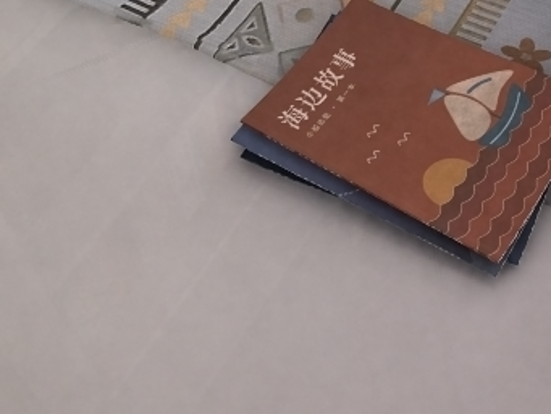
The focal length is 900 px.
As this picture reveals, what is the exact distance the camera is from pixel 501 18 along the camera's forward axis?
77.4 cm

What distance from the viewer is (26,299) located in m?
0.657

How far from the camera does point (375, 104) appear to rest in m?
0.708

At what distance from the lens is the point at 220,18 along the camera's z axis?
799mm

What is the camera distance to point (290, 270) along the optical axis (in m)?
0.653

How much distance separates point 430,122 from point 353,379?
21.2cm

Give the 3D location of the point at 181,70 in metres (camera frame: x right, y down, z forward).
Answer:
(-0.080, -0.117, 0.771)

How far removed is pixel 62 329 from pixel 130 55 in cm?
26.1

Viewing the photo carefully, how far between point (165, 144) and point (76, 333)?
171 mm

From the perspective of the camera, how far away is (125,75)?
0.773 metres

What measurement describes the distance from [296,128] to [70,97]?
20.3 centimetres

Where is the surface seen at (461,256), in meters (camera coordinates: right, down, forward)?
(0.132, 0.035, 0.637)

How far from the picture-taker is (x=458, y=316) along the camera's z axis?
0.623m

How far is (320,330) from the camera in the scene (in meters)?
0.625
